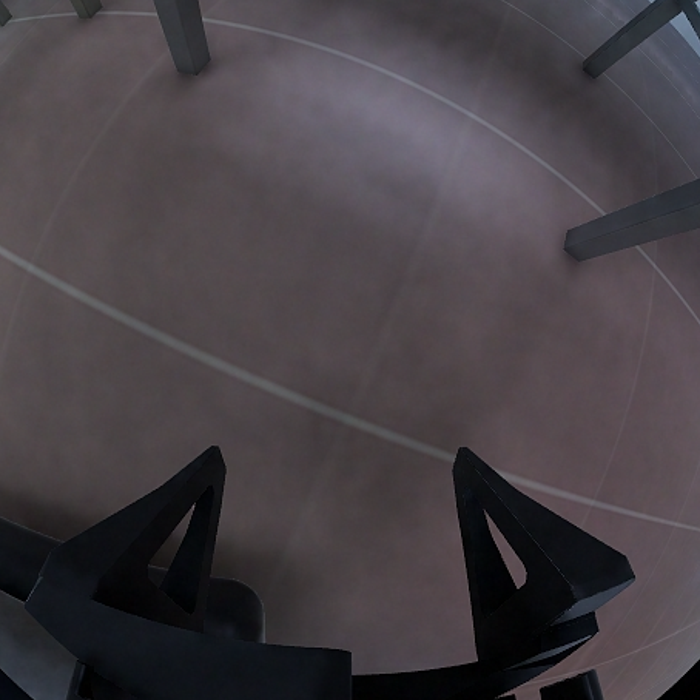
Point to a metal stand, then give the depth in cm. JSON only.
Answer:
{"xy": [622, 224], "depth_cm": 20.9}

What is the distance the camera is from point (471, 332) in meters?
0.266

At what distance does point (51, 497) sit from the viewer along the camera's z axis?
20.6 centimetres

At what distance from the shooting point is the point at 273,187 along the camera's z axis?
240 millimetres

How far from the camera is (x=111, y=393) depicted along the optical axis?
220 millimetres

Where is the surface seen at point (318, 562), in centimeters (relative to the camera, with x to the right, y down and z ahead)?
(-2.5, 17.3, 24.7)

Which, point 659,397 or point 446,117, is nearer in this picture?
point 446,117

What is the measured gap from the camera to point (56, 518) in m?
0.206

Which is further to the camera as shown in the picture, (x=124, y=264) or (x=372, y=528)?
(x=372, y=528)

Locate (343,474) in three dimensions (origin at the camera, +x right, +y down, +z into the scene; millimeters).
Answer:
(-5, 93, 250)

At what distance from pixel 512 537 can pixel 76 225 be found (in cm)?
33.6

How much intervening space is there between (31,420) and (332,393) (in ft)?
0.866

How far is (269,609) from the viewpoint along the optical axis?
0.239 m

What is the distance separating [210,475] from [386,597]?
0.245m

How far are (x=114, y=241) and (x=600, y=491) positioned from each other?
0.531 meters

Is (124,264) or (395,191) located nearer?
(124,264)

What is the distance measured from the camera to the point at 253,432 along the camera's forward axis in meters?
0.239

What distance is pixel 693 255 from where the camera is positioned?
0.341m
